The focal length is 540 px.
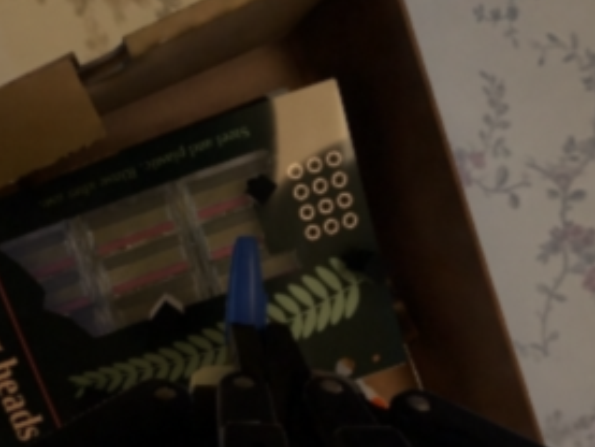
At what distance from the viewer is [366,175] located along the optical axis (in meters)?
0.278

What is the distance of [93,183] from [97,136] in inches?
2.23

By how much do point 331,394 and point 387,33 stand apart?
149 millimetres

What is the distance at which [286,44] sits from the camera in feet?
0.969

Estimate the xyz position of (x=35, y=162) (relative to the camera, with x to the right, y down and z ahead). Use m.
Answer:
(-0.083, -0.020, 0.163)

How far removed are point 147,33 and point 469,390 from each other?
216mm

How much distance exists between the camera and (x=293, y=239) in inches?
9.42

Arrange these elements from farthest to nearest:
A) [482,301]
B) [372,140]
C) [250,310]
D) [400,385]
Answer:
[400,385]
[372,140]
[482,301]
[250,310]

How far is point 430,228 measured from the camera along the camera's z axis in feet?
0.803

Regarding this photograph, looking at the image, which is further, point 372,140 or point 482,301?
point 372,140

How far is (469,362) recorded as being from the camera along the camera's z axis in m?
0.262

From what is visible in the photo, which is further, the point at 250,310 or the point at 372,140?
the point at 372,140

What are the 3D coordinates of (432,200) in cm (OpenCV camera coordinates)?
(5.3, -0.8, 23.5)

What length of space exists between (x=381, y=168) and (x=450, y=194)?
47 millimetres

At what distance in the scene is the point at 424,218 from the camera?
0.246 m

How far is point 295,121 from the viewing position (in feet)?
0.765

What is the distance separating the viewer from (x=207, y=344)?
0.233 meters
